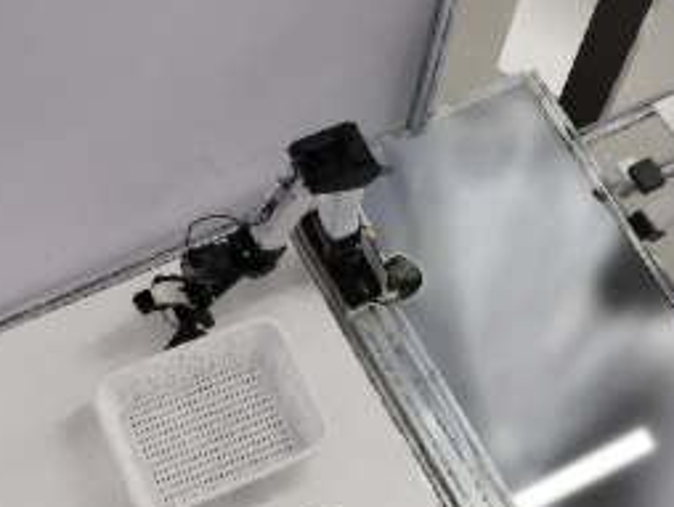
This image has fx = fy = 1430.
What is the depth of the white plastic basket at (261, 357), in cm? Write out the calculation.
Actual span ≈ 35.3 cm
Opposite edges: (111, 456), (307, 375)
Apparent span = √((307 − 111)² + (456 − 375)²) = 212 px
Distance = focal length × actual span ÷ apparent span = 1430 × 35.3 ÷ 212 = 238.1 cm
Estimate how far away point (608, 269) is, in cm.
267.8
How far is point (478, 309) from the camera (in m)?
2.623
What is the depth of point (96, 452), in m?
2.453
